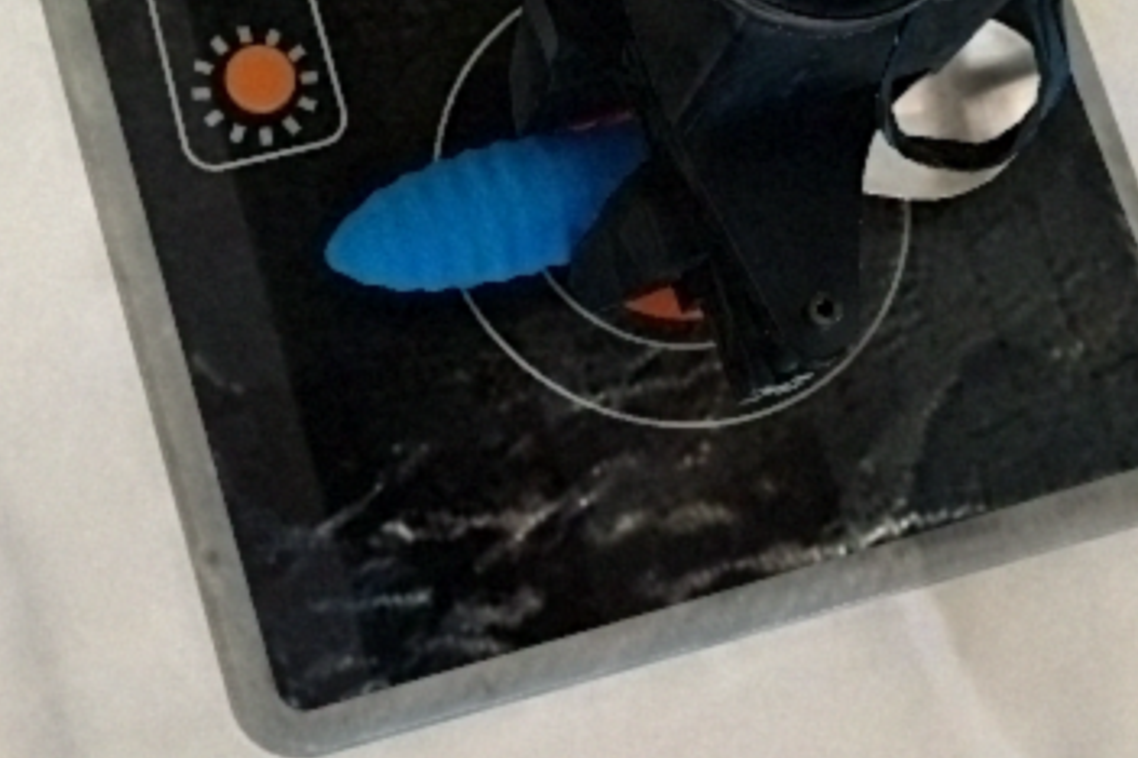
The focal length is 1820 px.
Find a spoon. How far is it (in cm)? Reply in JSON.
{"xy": [468, 231], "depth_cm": 31.2}
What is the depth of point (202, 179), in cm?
32.8
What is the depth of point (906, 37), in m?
0.236
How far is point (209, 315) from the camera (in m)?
0.323
